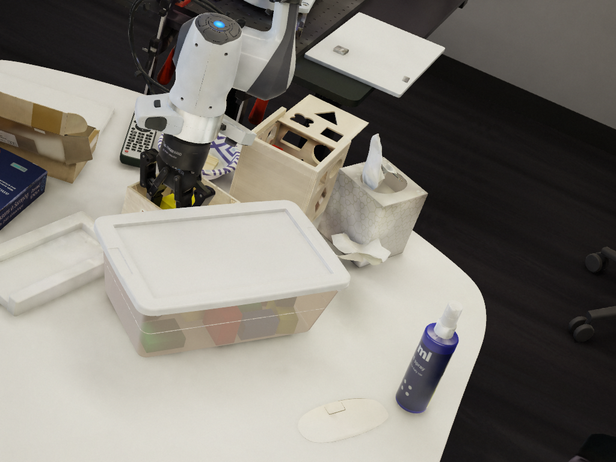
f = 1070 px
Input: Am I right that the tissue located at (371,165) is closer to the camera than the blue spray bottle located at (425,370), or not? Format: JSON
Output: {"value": false}
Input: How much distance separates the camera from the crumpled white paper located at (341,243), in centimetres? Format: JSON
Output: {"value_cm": 174}
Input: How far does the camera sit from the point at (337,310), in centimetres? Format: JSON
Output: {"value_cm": 169}
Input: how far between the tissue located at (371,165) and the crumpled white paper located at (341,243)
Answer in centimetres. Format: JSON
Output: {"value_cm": 14}
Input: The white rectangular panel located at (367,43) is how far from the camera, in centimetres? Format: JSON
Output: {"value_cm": 215}
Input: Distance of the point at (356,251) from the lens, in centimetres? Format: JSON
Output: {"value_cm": 169}
